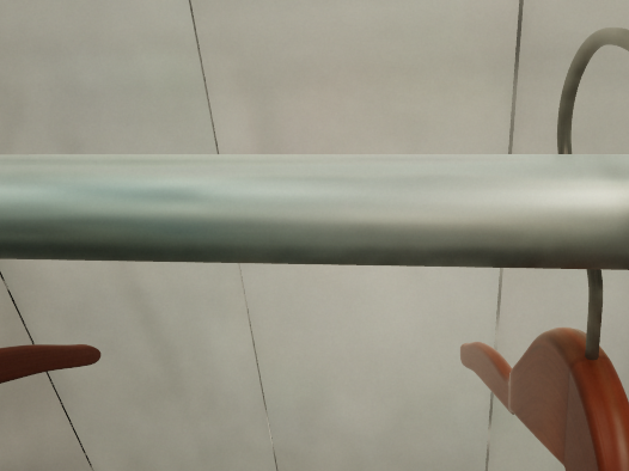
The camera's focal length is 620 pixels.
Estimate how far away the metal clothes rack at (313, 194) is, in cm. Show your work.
True span ≈ 2.5 cm
Edges: (377, 154), (377, 265)
Span in the image = 265 - 154 = 111 px
Distance from the camera = focal length · true span / span in the image = 620 · 2.5 / 111 = 14.0 cm
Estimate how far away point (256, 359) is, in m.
1.092
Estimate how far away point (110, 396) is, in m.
1.207
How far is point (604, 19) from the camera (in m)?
0.681
